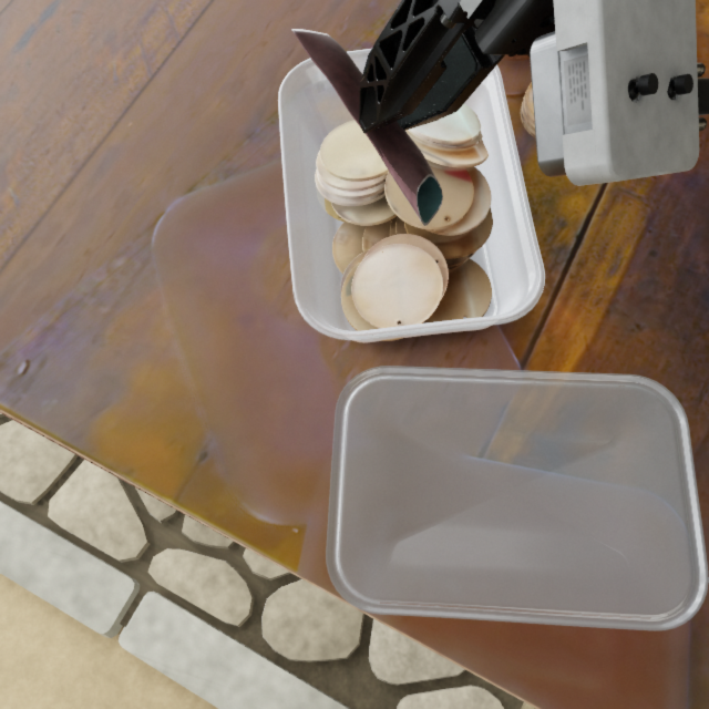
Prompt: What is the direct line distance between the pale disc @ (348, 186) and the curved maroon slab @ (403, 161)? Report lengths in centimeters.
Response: around 10.3 cm

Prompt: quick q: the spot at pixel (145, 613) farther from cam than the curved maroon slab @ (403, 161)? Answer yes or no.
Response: yes

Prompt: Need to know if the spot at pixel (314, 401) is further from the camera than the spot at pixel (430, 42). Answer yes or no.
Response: yes

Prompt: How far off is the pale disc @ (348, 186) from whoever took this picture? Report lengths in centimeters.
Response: around 39.4 cm

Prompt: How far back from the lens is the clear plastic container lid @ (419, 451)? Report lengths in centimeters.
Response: around 36.2 cm

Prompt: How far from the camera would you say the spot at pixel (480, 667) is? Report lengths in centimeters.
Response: around 32.4 cm

